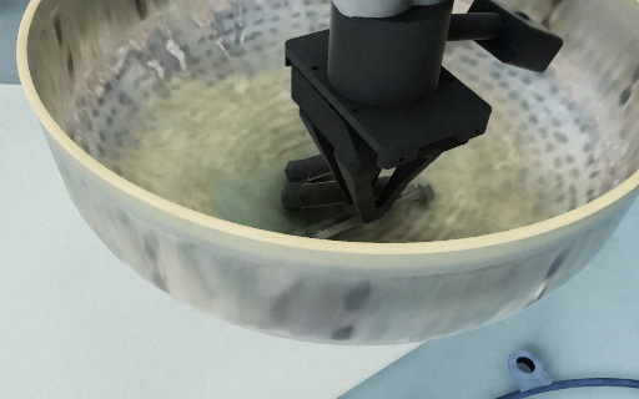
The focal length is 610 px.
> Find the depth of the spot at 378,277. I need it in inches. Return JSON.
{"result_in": 9}
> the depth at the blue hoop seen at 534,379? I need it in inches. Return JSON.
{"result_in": 13}
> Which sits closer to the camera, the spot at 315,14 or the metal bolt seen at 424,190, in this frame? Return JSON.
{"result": "metal bolt seen at 424,190"}
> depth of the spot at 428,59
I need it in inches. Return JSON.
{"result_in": 11}
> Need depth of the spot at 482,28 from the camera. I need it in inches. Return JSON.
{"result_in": 13}
